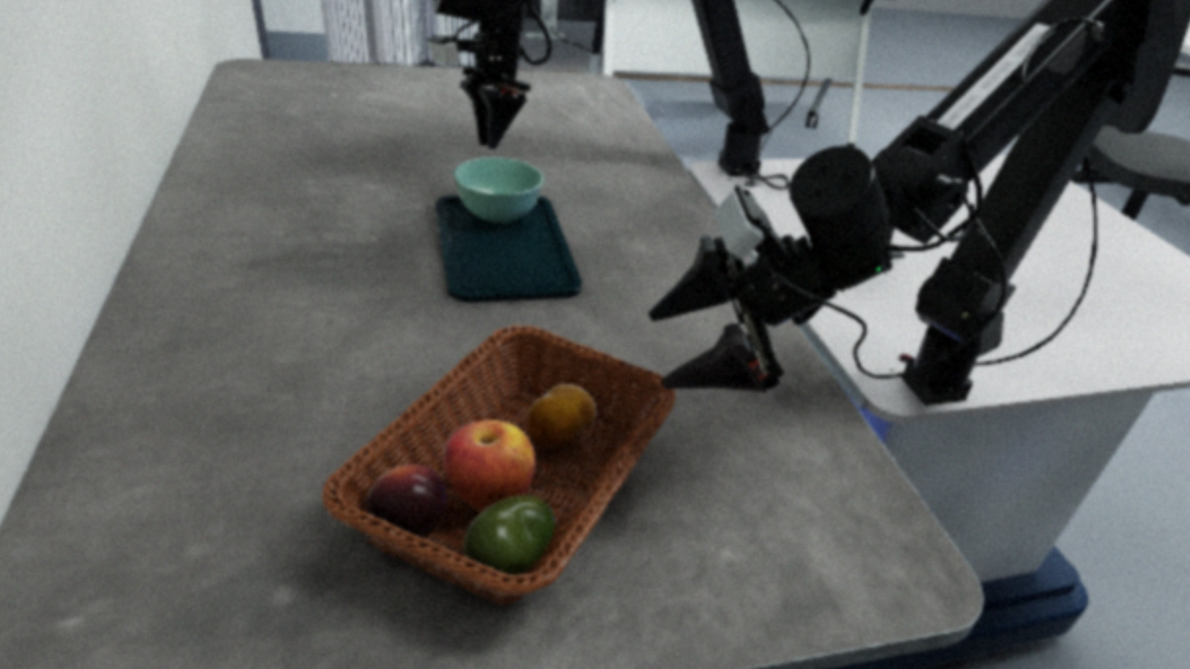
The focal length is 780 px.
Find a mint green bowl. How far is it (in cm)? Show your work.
Position in the image: (493, 197)
Edge pixels: (458, 190), (540, 190)
Span in pixels = 540 − 458 = 82 px
Physical span ≈ 10.8 cm
Distance from the camera = focal length × physical span / span in pixels = 780 × 10.8 / 82 = 102.7 cm
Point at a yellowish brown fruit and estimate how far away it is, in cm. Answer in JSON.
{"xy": [545, 414], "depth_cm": 70.6}
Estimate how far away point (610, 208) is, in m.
1.18
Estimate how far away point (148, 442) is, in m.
0.70
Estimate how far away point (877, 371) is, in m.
0.91
